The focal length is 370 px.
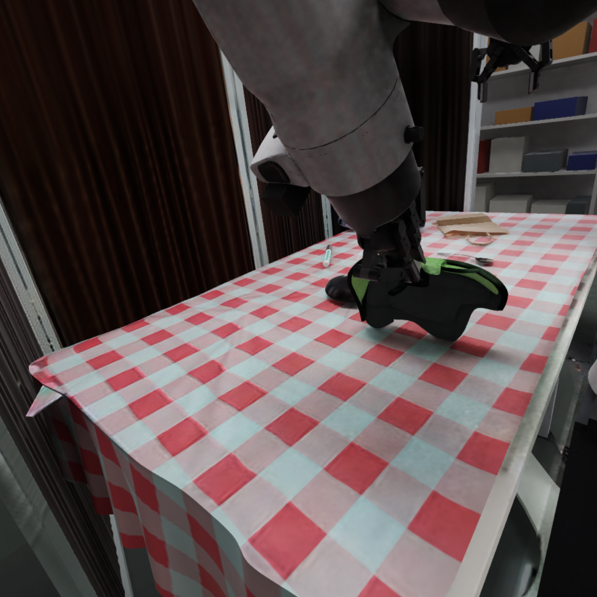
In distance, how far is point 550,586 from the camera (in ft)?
1.39

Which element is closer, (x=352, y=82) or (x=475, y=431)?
(x=352, y=82)

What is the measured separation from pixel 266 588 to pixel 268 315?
0.42 m

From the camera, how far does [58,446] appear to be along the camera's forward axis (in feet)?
1.86

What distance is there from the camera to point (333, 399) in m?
0.41

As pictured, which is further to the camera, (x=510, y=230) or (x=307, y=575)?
(x=510, y=230)

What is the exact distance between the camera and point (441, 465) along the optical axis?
311mm

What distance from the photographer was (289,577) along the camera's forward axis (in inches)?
9.61

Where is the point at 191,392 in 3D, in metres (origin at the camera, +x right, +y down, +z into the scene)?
(-0.130, 0.114, 0.451)

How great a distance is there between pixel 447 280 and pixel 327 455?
24.5 cm

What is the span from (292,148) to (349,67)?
6.2 cm

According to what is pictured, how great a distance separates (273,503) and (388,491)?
0.09 m

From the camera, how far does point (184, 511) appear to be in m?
0.34

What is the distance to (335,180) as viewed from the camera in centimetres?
25.3

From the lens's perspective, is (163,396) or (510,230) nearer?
(163,396)

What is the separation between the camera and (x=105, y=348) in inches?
23.13

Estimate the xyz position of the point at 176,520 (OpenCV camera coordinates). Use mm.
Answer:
(-118, 213, 355)
